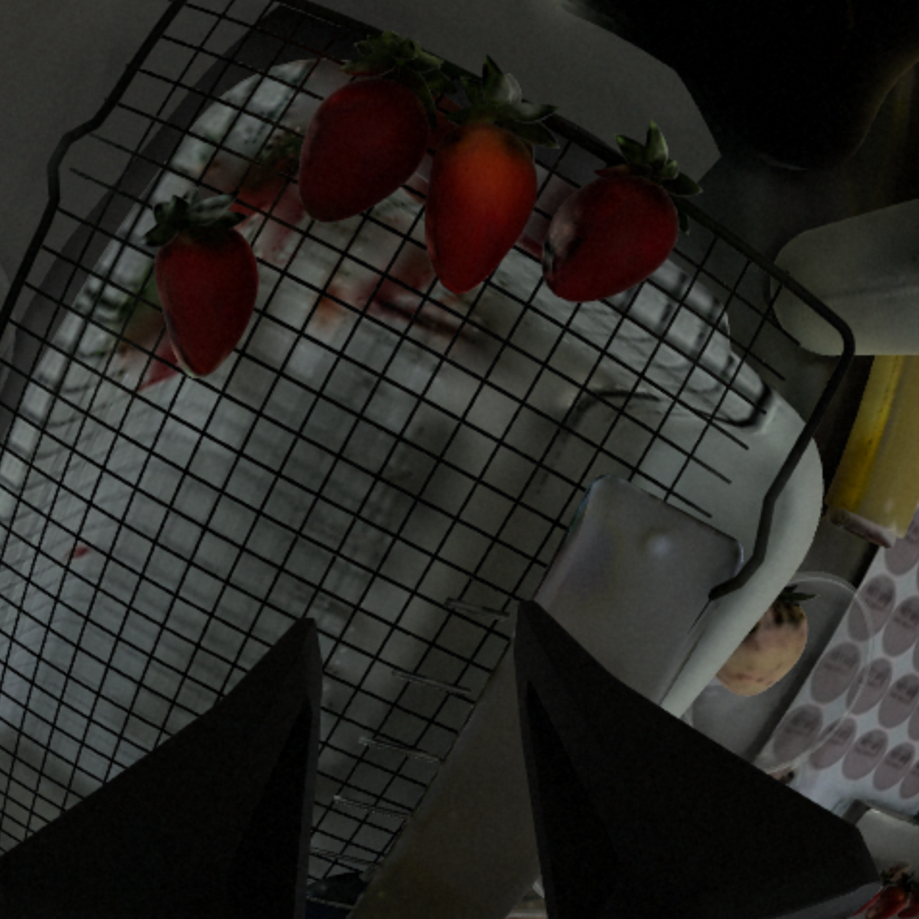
**Question:** In this image, how far are the gripper's fingertips from the strawberries at x=363, y=126, in mm?
**Answer:** Roughly 123 millimetres

**Question:** Determine the vertical component, in the gripper camera image, of the black wire rack at x=771, y=271's offset from the gripper's pointing line. (Unit: mm)
**Answer:** Up by 53 millimetres

**Question:** What's the camera's distance to the black wire rack at x=771, y=271, in mm?
**Answer:** Roughly 172 millimetres

**Question:** how much do we shift the wrist sideways to center the fingers on the black wire rack at x=771, y=271
(Unit: mm)
**Answer:** Right by 111 millimetres

**Question:** Need to align with the point at x=715, y=319: what's my horizontal and vertical correction, in mm?
**Answer:** Right by 100 millimetres, up by 33 millimetres

**Question:** Shift needed to aim at the point at x=663, y=236, excluding any forward motion, in mm?
**Answer:** Right by 68 millimetres, up by 63 millimetres

